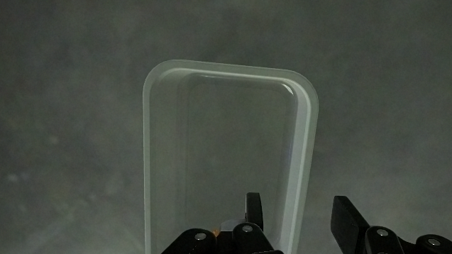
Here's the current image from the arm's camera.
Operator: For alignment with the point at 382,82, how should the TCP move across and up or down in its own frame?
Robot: right by 6.9 centimetres / up by 6.5 centimetres
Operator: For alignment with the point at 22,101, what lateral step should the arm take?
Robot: left by 19.7 centimetres
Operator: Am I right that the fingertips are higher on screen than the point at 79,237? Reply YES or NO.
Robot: YES
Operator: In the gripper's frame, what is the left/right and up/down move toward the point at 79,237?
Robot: left by 17.3 centimetres / down by 6.6 centimetres
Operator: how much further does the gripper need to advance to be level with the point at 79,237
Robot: 8.1 centimetres
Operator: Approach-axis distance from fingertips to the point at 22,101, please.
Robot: 8.3 centimetres
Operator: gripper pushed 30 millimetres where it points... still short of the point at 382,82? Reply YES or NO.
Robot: YES
